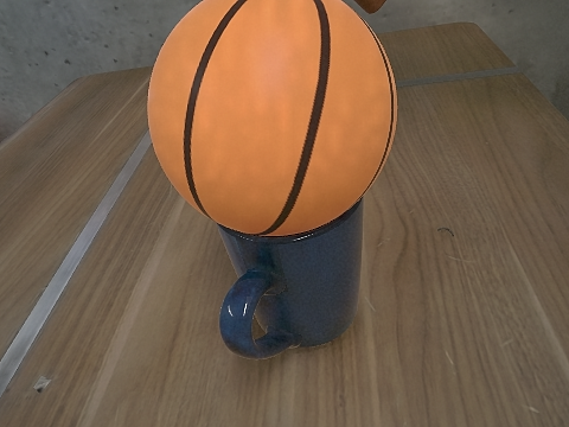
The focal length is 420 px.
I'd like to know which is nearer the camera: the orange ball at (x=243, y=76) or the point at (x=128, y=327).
It looks like the orange ball at (x=243, y=76) is nearer.
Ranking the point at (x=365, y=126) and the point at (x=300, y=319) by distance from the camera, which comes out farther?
Farther: the point at (x=300, y=319)
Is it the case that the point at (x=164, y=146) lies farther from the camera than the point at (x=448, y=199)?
no
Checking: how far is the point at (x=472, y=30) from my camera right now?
Approximately 26.4 inches.
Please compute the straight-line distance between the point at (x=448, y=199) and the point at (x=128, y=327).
Approximately 11.1 inches.
